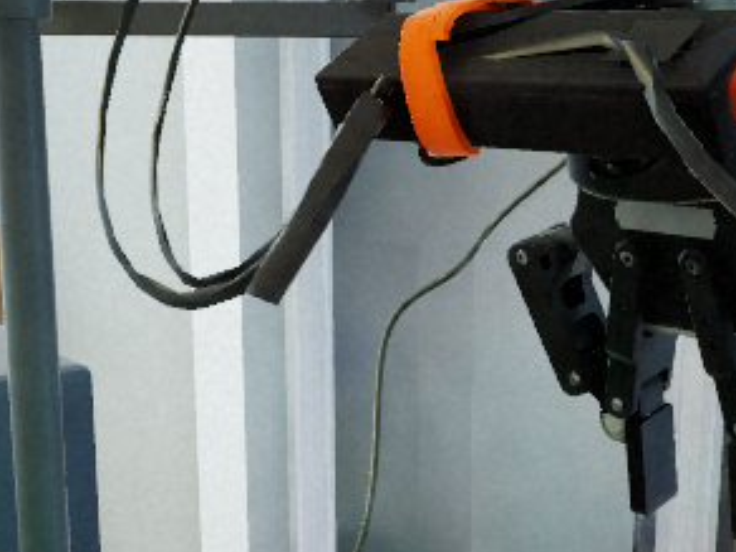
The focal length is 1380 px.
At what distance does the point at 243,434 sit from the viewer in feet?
5.689

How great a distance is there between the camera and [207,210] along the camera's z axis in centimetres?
173.3

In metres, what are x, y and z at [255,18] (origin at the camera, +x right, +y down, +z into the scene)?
(-0.077, -0.176, 0.977)

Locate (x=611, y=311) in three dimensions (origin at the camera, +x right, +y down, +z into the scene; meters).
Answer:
(0.082, 0.012, 0.467)

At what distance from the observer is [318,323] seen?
1.766 metres

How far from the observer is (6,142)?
2.597 feet

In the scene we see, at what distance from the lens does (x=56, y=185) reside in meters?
2.057

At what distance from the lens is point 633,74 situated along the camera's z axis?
33.6 cm

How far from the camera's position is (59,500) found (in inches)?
32.87

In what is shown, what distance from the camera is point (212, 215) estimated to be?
1.726m

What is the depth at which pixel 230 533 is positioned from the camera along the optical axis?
1.786 meters
